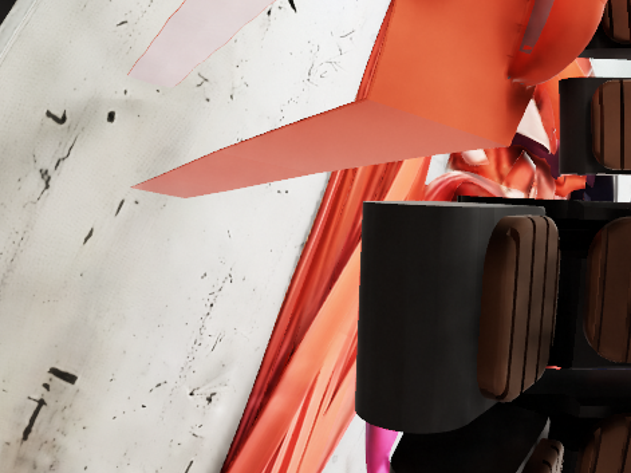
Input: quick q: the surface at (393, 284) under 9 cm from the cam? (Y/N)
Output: Y
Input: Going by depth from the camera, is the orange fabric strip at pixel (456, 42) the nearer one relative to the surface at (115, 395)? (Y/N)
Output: Y
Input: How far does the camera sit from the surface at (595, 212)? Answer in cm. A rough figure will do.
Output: I'd say 6 cm.
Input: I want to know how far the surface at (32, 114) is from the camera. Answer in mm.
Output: Maybe 373 mm.
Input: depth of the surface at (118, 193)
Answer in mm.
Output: I'd estimate 408 mm.
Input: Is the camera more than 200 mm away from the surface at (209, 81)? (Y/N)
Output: Y
